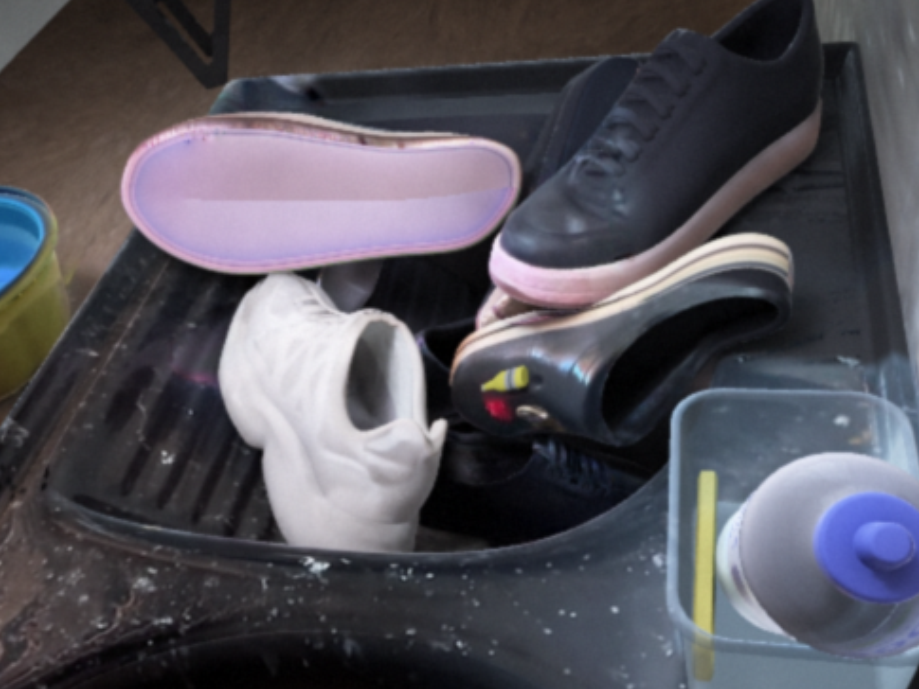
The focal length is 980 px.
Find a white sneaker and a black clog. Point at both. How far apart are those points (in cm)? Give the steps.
White sneaker: at (315, 417), depth ~ 58.8 cm
Black clog: at (648, 322), depth ~ 55.4 cm
Difference in the image plane ~ 19.9 cm
Depth difference = 58.8 - 55.4 = 3.4 cm
Distance = sqrt(difference in the image plane**2 + depth difference**2) = sqrt(19.9**2 + 3.4**2) = 20.2 cm
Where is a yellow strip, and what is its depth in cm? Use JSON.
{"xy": [707, 582], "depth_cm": 43.1}
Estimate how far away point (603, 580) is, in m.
0.482
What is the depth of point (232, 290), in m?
0.747
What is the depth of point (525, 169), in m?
0.738
